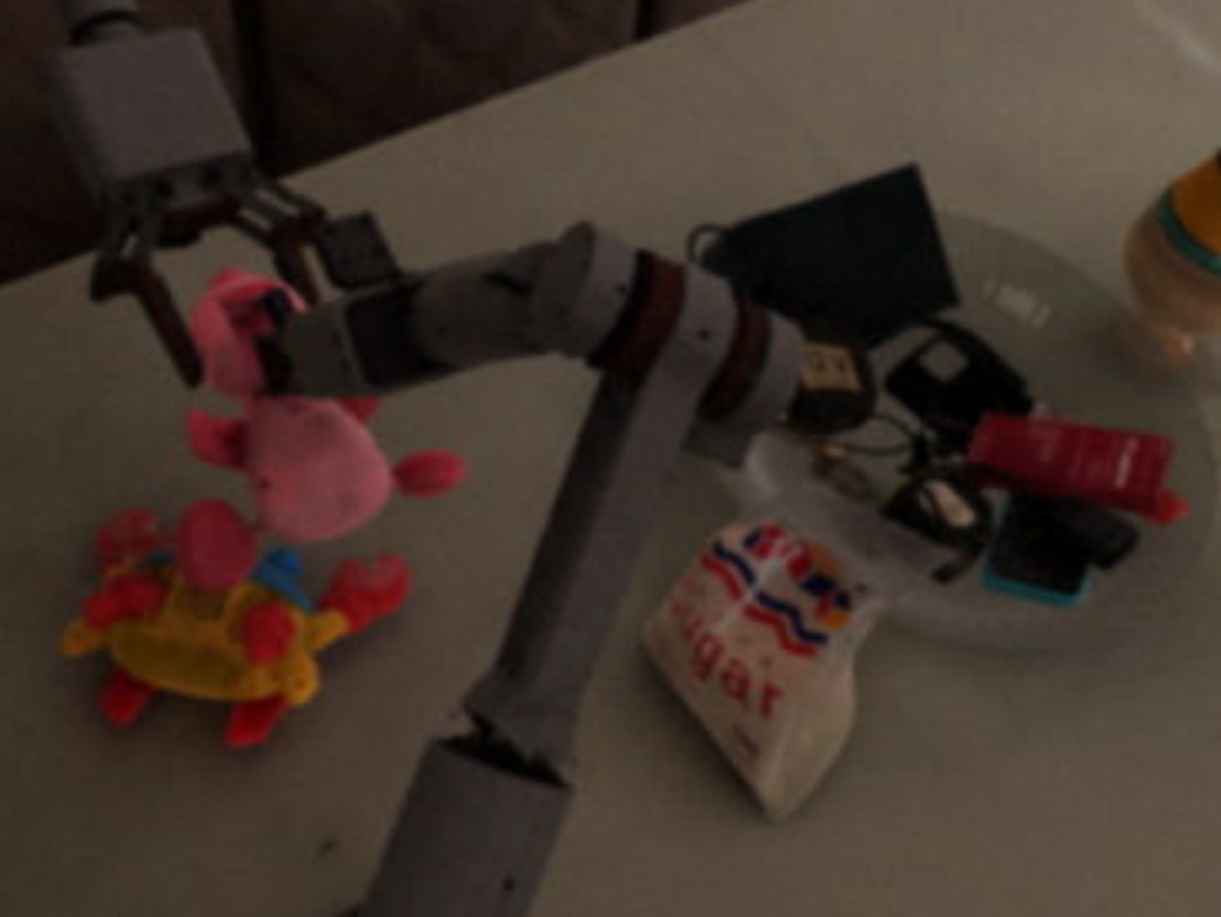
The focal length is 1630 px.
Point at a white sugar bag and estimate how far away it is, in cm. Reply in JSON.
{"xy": [811, 584], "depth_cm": 94.9}
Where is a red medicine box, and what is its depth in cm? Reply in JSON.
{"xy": [1025, 453], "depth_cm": 114.7}
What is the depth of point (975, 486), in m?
1.130
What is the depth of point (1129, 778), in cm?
107.6
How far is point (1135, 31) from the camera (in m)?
1.653
